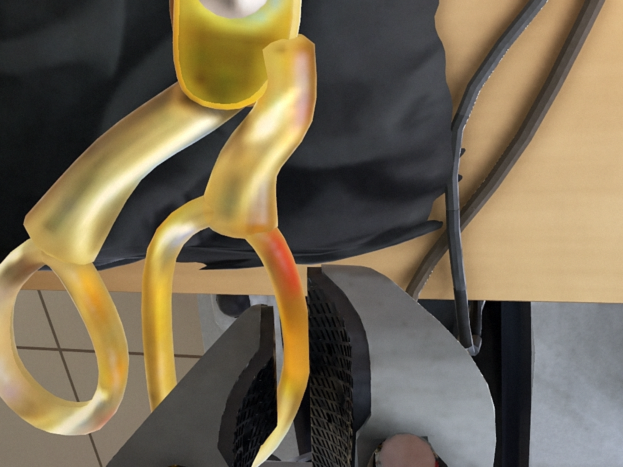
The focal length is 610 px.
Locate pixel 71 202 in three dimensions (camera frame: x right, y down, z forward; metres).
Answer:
(-0.044, -0.006, 0.112)

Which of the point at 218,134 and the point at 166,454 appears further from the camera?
the point at 218,134

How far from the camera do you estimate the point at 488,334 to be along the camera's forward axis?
3.164ft

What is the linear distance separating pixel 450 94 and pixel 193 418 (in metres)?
0.176

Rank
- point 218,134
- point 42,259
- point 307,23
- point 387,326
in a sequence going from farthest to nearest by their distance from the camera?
point 218,134
point 307,23
point 42,259
point 387,326

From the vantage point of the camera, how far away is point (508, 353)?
78.4 cm

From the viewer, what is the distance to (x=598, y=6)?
211 mm

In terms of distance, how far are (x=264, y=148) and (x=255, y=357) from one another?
3.7cm

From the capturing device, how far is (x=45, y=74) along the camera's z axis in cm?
23.8

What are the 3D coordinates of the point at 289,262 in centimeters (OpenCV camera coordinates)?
(-0.4, 0.6, 11.8)

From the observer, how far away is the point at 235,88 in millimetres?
104

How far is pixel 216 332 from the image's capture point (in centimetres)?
85.6

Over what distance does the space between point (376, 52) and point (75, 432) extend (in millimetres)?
155

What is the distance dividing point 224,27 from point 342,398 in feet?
0.210

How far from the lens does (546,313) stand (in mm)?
702

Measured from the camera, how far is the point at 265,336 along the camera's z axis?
0.112 meters

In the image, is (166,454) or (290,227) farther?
(290,227)
